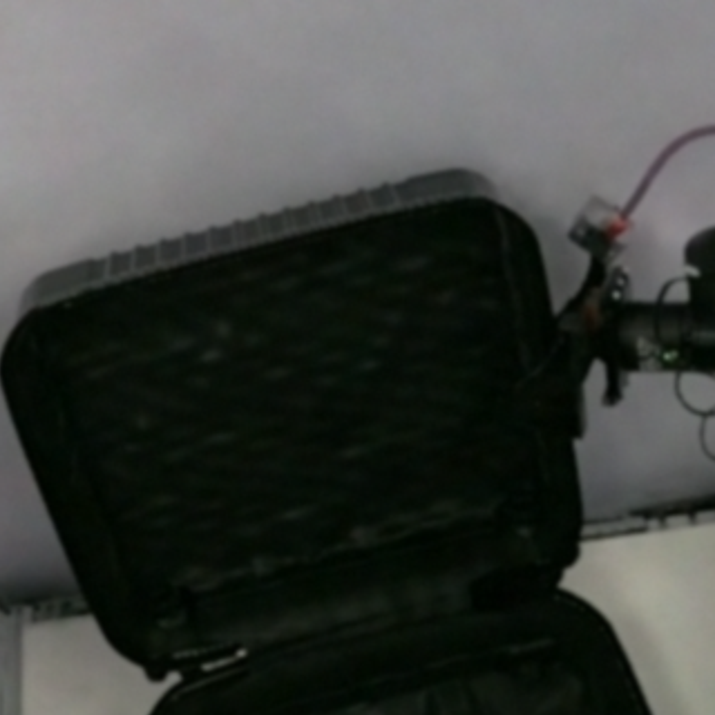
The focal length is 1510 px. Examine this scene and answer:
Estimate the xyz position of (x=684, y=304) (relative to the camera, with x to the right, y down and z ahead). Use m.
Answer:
(0.251, -0.040, 1.157)

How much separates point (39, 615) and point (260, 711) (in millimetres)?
315

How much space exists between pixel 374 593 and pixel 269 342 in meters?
0.235

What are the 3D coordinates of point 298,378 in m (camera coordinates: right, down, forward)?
(-0.050, 0.018, 1.270)

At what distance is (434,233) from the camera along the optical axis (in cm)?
121.7

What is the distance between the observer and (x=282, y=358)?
1.257 metres

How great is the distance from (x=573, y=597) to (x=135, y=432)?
0.403 m

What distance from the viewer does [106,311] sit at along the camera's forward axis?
3.969ft

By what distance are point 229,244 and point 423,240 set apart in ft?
0.559

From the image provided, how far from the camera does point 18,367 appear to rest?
3.760ft

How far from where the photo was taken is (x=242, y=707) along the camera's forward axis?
1289 millimetres

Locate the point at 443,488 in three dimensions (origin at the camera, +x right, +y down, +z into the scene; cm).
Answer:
(7.7, 11.7, 134.7)

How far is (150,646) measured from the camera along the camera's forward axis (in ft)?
4.257

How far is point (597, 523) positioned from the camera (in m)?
1.492

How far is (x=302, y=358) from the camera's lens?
4.131 ft

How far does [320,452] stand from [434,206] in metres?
0.290

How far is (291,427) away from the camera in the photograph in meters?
1.292

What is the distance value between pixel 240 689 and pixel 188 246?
390mm
